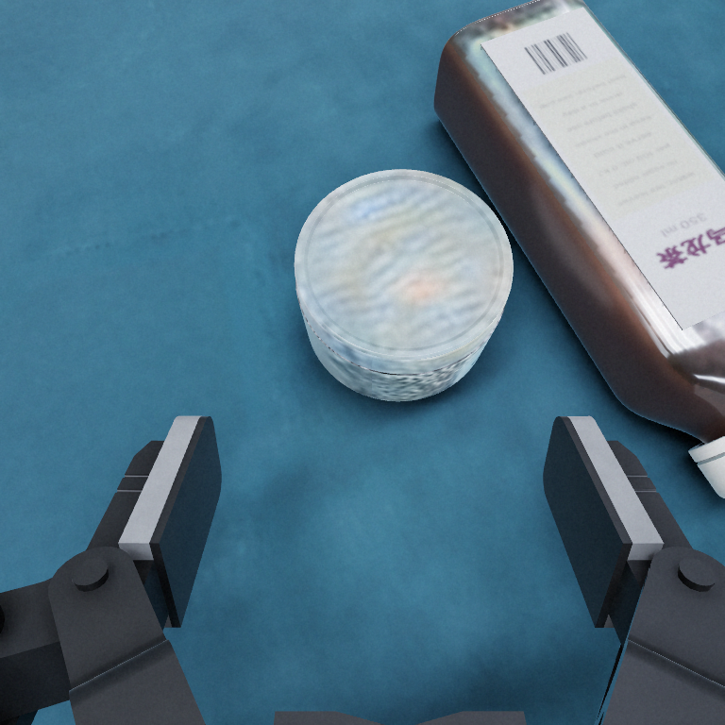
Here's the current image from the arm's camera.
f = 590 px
Query: Would you say the round jar at (352, 377) or the spot at pixel (181, 430) is farther from the camera?
A) the spot at pixel (181, 430) B) the round jar at (352, 377)
Result: B
Query: Which one's nearer, the spot at pixel (13, 38) or the spot at pixel (405, 520)?
A) the spot at pixel (405, 520) B) the spot at pixel (13, 38)
Result: A
Query: Tell me how far into the scene the spot at pixel (297, 716) sits, measured from the camera.
A) 0.05 metres B) 0.12 metres C) 0.07 metres D) 0.03 metres
Result: C
Query: Work out which of the spot at pixel (14, 80) and the spot at pixel (417, 665) is closer to the camera.
A) the spot at pixel (417, 665) B) the spot at pixel (14, 80)
Result: A
Query: So how far away from us is the spot at pixel (158, 83) in this picture?
A) 0.35 metres B) 0.23 metres C) 0.53 metres
Result: B
